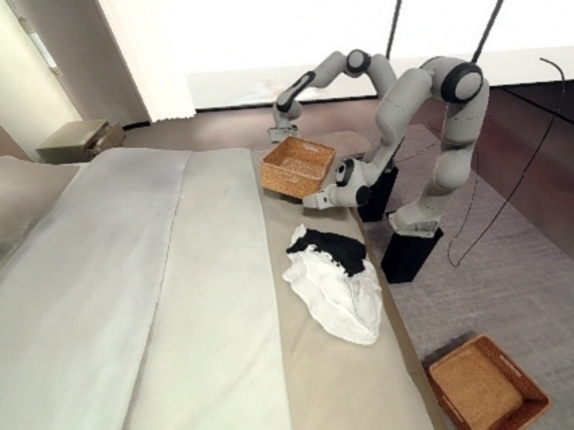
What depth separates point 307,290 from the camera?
34.68 inches

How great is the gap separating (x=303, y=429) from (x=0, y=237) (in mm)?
1527

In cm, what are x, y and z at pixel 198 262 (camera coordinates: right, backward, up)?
(-36.7, -101.3, -19.7)

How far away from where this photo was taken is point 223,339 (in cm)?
80.0

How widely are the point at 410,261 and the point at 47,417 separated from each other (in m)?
1.462

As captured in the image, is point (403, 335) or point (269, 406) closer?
point (269, 406)

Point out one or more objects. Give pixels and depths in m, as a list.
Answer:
- white clothes [325, 280]: 0.859 m
- black clothes [350, 260]: 0.957 m
- brown woven box [295, 174]: 1.056 m

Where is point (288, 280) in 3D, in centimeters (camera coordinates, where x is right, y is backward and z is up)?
(0.5, -94.7, -25.2)

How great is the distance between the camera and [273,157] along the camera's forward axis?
1.228m

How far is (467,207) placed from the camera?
1867 millimetres

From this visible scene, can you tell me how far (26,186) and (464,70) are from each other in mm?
2019

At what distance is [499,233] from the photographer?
1.685m

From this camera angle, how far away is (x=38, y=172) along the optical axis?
4.682ft

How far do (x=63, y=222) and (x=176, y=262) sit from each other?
60.2 cm

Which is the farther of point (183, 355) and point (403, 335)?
point (403, 335)

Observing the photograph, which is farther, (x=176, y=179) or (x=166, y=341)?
(x=176, y=179)

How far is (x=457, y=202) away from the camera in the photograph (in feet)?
6.271

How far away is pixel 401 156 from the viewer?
7.816ft
